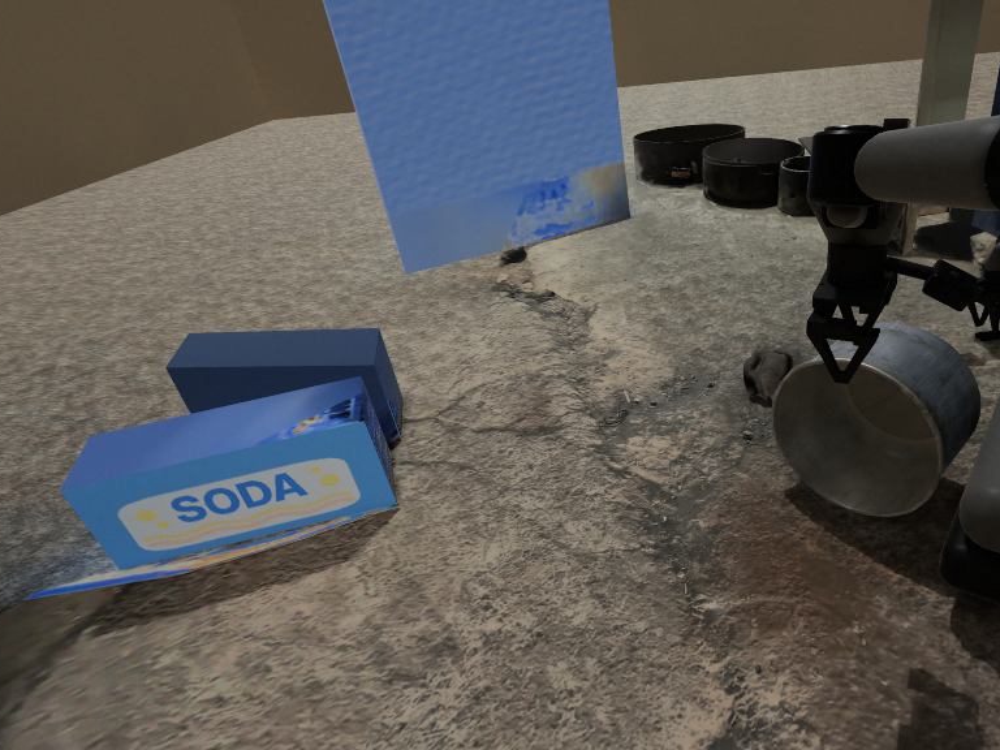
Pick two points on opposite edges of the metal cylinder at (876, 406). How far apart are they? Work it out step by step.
Physical size ≈ 29.0 cm
Endpoints: (819, 494), (926, 331)
Apparent size = √((926 - 819)² + (494 - 331)²) = 195 px
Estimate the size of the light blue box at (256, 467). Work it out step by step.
Physical size ≈ 48.2 cm
Endpoints: (75, 510), (383, 437)
Apparent size = √((383 - 75)² + (510 - 437)²) = 317 px
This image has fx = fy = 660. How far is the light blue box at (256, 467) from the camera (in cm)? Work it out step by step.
Distance = focal length · physical size / apparent size = 660 · 48.2 / 317 = 100.4 cm
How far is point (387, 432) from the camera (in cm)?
131.2
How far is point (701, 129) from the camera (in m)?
2.676
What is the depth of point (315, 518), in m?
1.136
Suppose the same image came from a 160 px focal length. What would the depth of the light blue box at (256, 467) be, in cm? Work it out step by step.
Distance = focal length · physical size / apparent size = 160 · 48.2 / 317 = 24.3 cm
